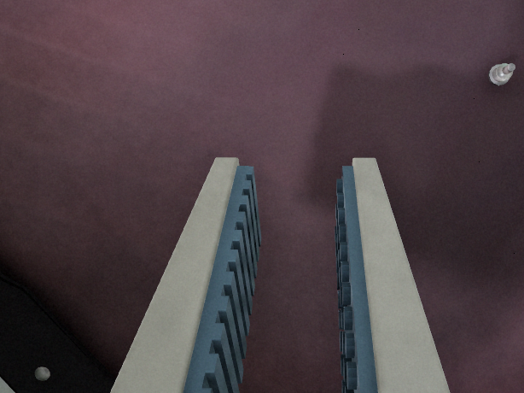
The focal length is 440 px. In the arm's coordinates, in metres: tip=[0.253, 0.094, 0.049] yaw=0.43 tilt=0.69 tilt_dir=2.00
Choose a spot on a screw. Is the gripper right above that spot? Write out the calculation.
Screw: at (505, 70)
Going straight down, the gripper lands at: (303, 203)
Offset right in the picture: about 0.056 m
Offset up in the picture: about 0.037 m
Picture right, in the arm's axes = (cos(yaw), sin(yaw)) = (cos(0.43), sin(0.43)) = (0.909, 0.417)
Picture up, in the arm's axes = (-sin(yaw), cos(yaw)) = (-0.417, 0.909)
Move = offset right * picture right + offset up * picture up = 0.056 * (0.909, 0.417) + 0.037 * (-0.417, 0.909) = (0.035, 0.057) m
Goal = tip + move = (0.253, 0.094) + (0.035, 0.057) = (0.288, 0.151) m
Distance to move = sqrt(0.035^2 + 0.057^2) = 0.067 m
Lined up (within 0.02 m)? 0.067 >= 0.02, so no
